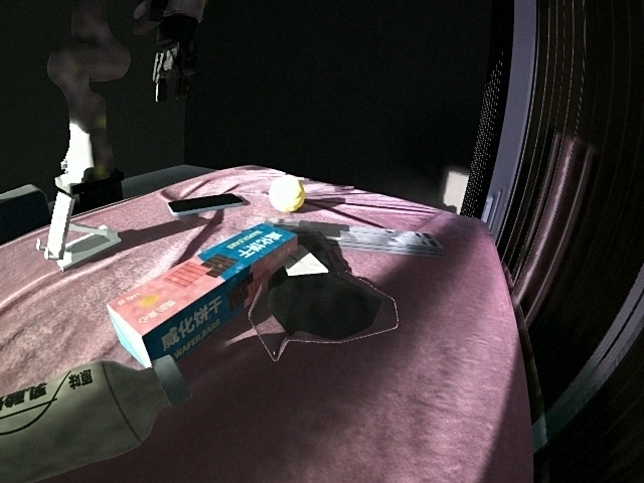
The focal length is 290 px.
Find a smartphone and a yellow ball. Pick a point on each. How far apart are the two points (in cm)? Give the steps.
Smartphone: pixel (227, 197), depth ≈ 57.2 cm
Yellow ball: pixel (285, 188), depth ≈ 50.5 cm
Gap in the image plane ≈ 13.0 cm
Depth gap = 57.2 - 50.5 = 6.7 cm
Straight-line distance = √(gap in the image plane² + depth gap²) = √(13.0² + 6.7²) = 14.6 cm
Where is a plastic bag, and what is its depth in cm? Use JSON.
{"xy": [288, 310], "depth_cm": 24.8}
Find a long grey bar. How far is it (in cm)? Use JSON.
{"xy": [401, 244], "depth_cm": 42.9}
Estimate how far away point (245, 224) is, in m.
0.47
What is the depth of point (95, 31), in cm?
45.2
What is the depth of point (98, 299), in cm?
24.7
